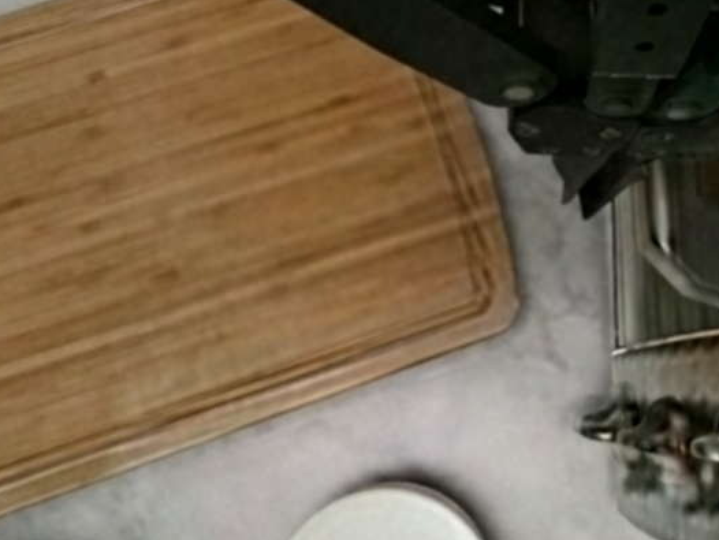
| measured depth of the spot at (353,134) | 0.422 meters |
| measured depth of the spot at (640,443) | 0.259 meters |
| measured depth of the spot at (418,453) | 0.404 meters |
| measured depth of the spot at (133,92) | 0.449 meters |
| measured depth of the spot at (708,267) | 0.201 meters |
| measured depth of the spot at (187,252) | 0.425 meters |
